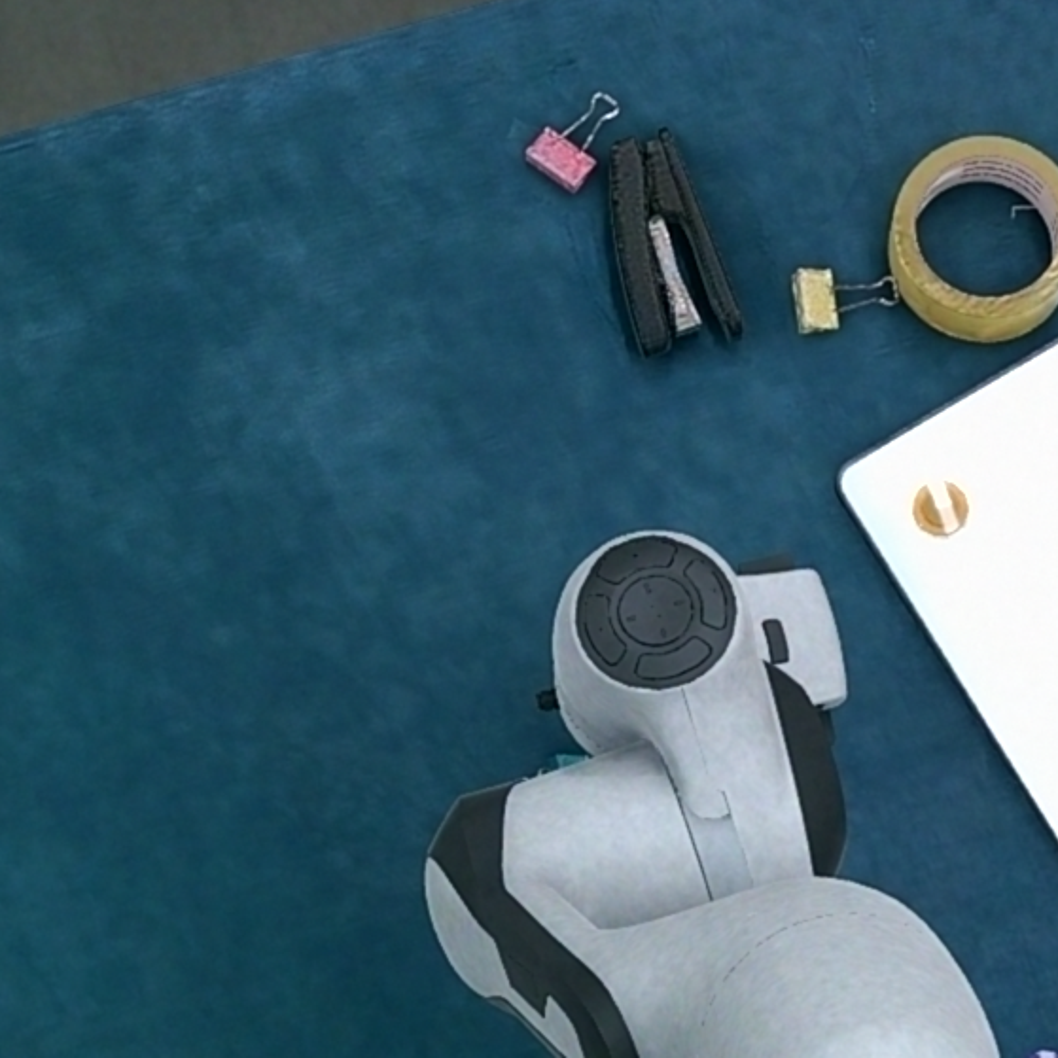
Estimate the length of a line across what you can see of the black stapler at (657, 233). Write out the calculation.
Real span ≈ 10.9 cm
Edges: (626, 138), (690, 331)
Span in the image = √((690 - 626)² + (331 - 138)²) = 203 px
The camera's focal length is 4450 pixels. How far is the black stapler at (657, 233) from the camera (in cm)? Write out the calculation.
Depth = focal length × real span / span in the image = 4450 × 10.9 / 203 = 238.9 cm
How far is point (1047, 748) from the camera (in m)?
2.313
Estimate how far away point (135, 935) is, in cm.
225.4
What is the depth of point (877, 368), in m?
2.361
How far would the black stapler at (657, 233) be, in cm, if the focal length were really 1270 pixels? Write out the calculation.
Depth = focal length × real span / span in the image = 1270 × 10.9 / 203 = 68.2 cm
